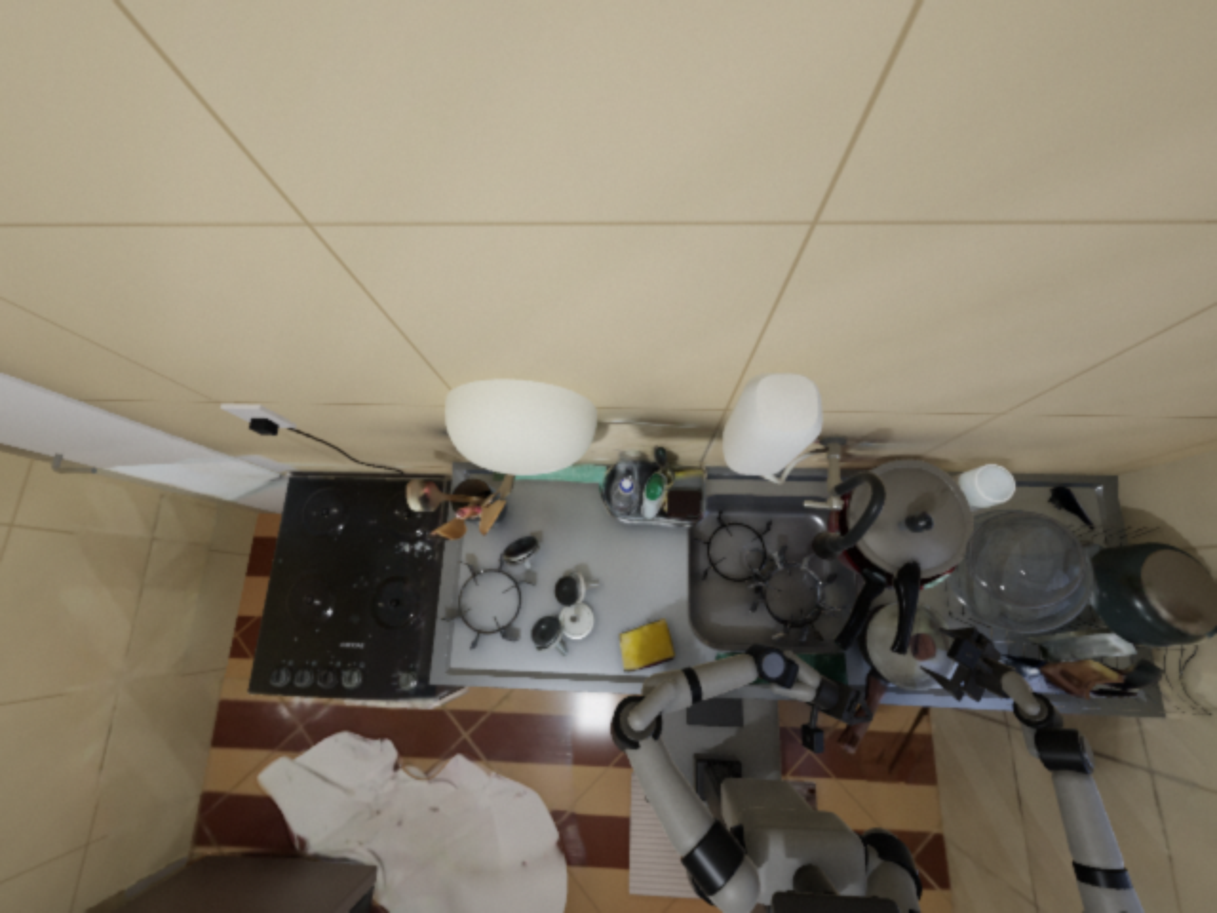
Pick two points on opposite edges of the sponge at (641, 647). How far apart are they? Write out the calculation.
True size ≈ 11.8 cm
Edge pixels: (622, 654), (670, 638)
Size in the image = √((670 - 622)² + (654 - 638)²) = 51 px
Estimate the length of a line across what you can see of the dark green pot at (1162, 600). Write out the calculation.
True size ≈ 20.2 cm
Edge pixels: (1153, 542), (1153, 646)
Size in the image = 646 - 542 = 104 px
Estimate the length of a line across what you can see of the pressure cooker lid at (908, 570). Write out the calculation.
True size ≈ 40.5 cm
Edge pixels: (894, 652), (928, 462)
Size in the image = √((928 - 894)² + (652 - 462)²) = 193 px
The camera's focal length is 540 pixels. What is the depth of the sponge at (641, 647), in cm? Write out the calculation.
Depth = focal length × true size / size in the image = 540 × 11.8 / 51 = 124.9 cm
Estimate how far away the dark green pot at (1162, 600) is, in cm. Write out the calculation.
Depth = focal length × true size / size in the image = 540 × 20.2 / 104 = 104.9 cm
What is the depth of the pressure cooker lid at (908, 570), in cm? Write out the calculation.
Depth = focal length × true size / size in the image = 540 × 40.5 / 193 = 113.3 cm
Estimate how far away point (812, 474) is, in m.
1.335
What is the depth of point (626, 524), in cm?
134.1
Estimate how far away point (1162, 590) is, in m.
1.041
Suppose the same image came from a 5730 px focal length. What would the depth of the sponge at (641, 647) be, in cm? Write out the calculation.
Depth = focal length × true size / size in the image = 5730 × 11.8 / 51 = 1325.8 cm
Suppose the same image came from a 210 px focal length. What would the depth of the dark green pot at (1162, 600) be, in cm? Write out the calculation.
Depth = focal length × true size / size in the image = 210 × 20.2 / 104 = 40.8 cm
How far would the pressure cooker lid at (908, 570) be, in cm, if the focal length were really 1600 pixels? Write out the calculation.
Depth = focal length × true size / size in the image = 1600 × 40.5 / 193 = 335.8 cm
